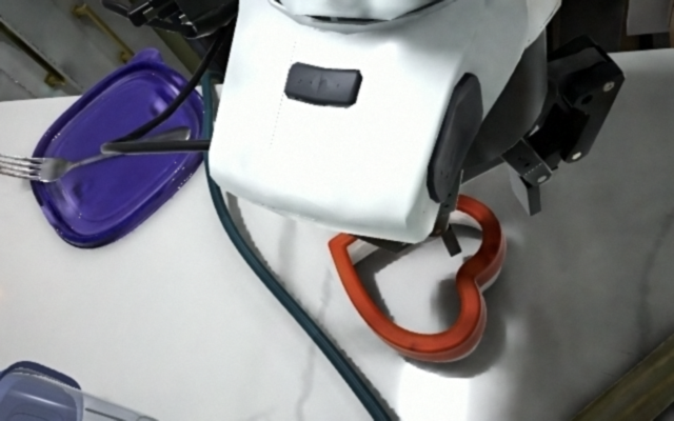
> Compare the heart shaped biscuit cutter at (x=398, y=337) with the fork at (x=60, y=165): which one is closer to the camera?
the heart shaped biscuit cutter
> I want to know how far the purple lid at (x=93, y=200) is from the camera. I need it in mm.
512 mm
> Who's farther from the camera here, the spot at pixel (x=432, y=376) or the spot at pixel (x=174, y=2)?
the spot at pixel (x=432, y=376)
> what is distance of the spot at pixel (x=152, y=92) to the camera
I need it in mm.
549 mm
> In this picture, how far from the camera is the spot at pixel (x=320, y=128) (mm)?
147 mm
